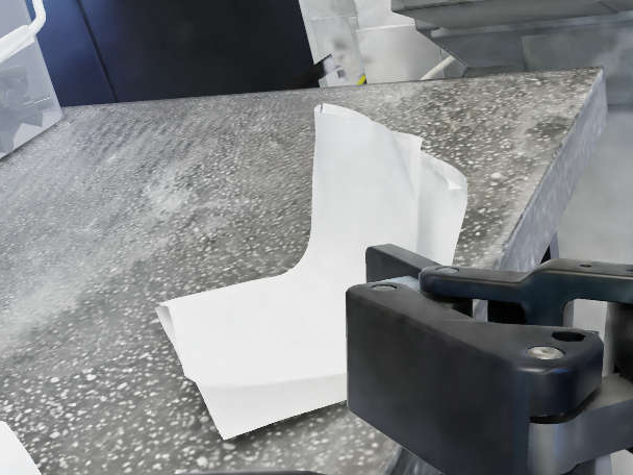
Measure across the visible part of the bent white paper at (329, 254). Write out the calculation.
True span: about 11.8 cm
Edge pixels: (207, 408), (423, 137)
Span in the image = sqrt((423 - 207)^2 + (408 - 137)^2) = 347 px
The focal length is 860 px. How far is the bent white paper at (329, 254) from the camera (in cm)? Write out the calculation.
Depth = focal length * true span / span in the image = 860 * 11.8 / 347 = 29.2 cm
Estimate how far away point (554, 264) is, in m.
0.175
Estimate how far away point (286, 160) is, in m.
0.491
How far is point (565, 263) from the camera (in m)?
0.176
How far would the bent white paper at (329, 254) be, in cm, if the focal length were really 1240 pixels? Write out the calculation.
Depth = focal length * true span / span in the image = 1240 * 11.8 / 347 = 42.2 cm
